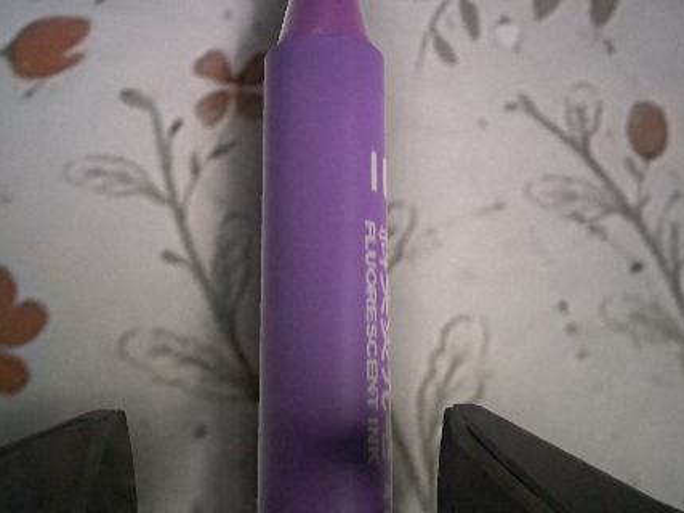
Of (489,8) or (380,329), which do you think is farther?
(489,8)

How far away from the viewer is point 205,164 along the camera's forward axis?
0.301 ft

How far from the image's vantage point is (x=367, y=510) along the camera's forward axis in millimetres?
70

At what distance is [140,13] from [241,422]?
58mm

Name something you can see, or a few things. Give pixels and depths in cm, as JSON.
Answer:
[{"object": "purple pen", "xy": [333, 149], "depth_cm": 7.6}]

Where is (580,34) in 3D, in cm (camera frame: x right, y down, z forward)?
(3.3, -3.1, 9.6)

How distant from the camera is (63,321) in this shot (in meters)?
0.088

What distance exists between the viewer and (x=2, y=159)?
0.092 metres

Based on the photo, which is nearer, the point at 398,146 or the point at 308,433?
the point at 308,433

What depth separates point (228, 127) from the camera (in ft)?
0.305

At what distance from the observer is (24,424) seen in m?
0.085

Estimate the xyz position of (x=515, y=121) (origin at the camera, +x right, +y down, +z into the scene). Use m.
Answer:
(0.023, -0.018, 0.093)

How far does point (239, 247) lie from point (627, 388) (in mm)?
52

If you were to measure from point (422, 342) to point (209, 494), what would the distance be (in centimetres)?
3.2

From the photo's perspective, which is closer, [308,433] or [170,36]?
[308,433]

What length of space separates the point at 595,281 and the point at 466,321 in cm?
1.7

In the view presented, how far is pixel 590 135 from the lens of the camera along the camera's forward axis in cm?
9.3

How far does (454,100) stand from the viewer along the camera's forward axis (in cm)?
9.4
